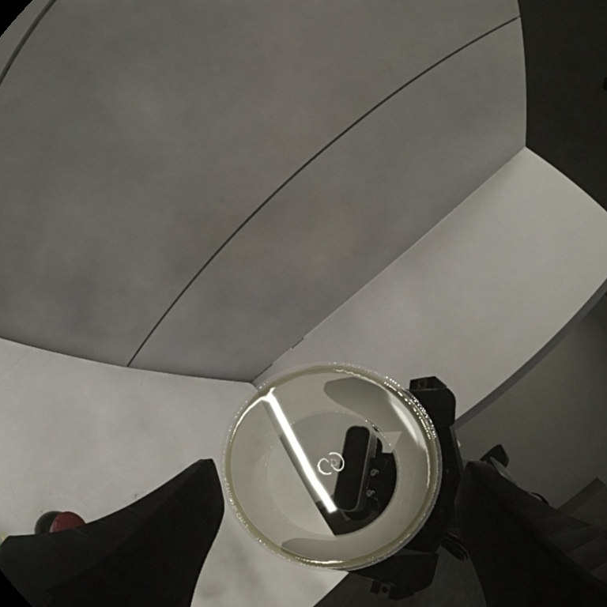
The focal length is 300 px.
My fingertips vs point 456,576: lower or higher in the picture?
The fingertips are higher in the picture.
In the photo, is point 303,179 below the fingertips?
No.
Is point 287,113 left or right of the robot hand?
Pretty sure it's left.
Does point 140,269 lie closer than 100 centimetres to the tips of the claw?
Yes
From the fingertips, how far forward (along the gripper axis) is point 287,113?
Still 28.2 centimetres.
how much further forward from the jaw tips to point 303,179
Close to 36.9 centimetres.
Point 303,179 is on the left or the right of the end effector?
I'd say left.
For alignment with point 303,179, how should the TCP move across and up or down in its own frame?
It's 5.4 centimetres left and 19.8 centimetres up.
